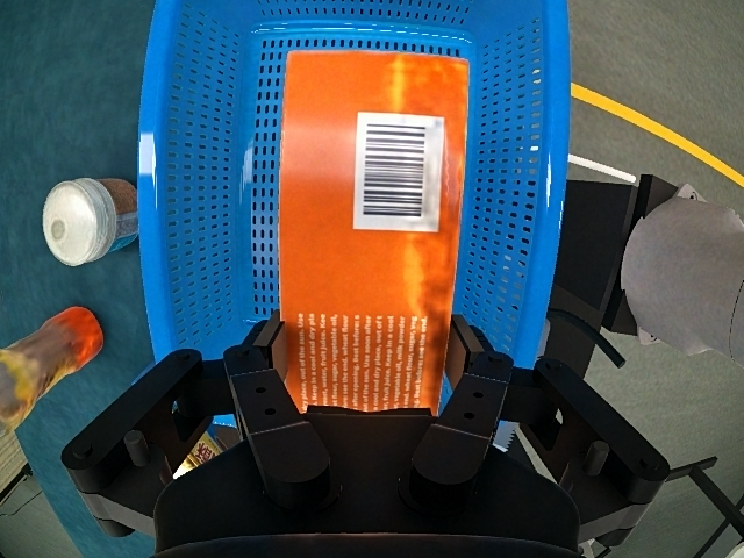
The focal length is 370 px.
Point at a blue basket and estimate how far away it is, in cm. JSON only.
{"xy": [494, 20], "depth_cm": 22.6}
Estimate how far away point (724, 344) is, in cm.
19.8
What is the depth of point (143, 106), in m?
0.182
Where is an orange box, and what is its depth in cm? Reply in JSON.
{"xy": [396, 243], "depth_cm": 12.9}
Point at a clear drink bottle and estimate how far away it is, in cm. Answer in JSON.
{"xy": [48, 366], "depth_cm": 24.2}
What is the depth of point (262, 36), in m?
0.260
